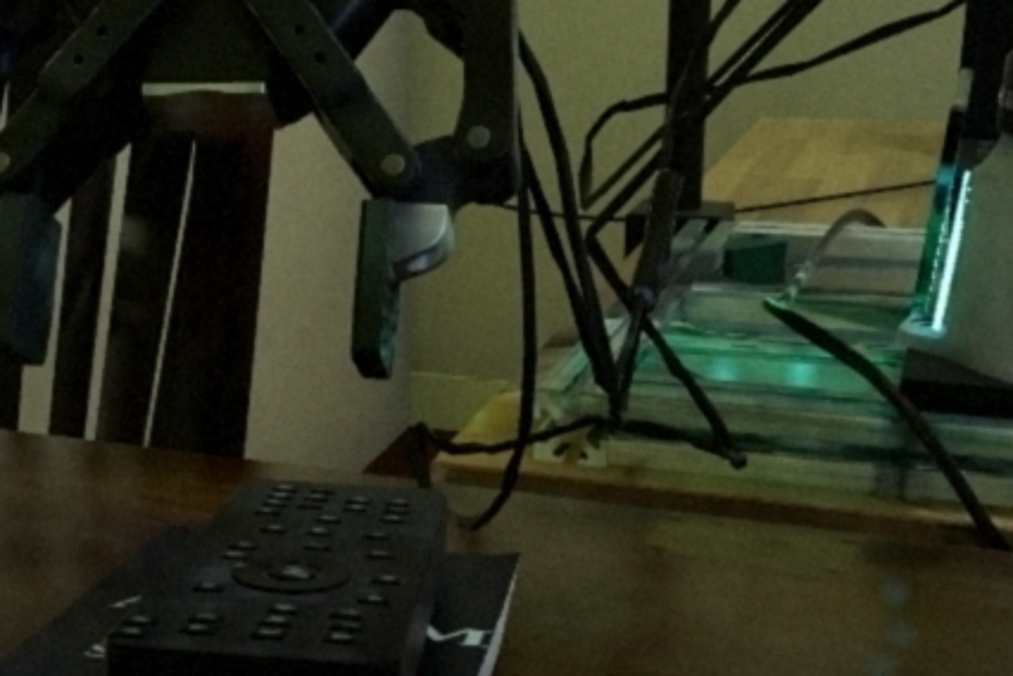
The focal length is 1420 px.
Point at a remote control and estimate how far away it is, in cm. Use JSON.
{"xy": [284, 658], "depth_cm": 26.9}
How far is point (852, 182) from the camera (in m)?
1.36
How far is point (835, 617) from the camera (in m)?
0.47
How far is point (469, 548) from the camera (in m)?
0.53
